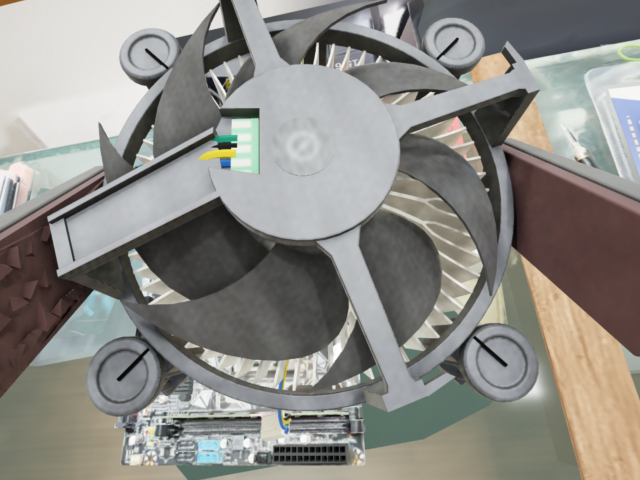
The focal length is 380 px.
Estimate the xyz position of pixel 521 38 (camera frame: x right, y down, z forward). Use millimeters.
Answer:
(210, -210, 398)

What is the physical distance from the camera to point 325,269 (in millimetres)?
75

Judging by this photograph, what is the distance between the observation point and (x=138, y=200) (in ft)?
0.207

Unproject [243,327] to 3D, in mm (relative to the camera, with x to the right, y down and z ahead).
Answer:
(-14, 15, 67)

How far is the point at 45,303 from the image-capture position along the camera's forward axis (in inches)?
2.52

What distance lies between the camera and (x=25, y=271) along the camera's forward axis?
0.060 metres

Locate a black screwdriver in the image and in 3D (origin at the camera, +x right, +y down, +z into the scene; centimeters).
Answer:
(586,155), at (21.4, -6.8, 30.7)

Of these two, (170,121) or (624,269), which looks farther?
(170,121)

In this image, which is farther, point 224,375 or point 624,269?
point 224,375

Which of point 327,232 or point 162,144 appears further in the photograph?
point 162,144

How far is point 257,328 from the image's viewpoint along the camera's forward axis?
0.223ft

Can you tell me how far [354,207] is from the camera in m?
0.061

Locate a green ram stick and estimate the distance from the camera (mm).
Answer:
(228,415), 253 mm

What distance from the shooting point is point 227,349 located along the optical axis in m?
0.068

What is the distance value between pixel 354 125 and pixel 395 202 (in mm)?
31

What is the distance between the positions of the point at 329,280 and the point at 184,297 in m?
0.038

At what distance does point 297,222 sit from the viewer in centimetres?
6.1

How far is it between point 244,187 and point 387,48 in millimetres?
57

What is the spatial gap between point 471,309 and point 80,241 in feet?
0.239
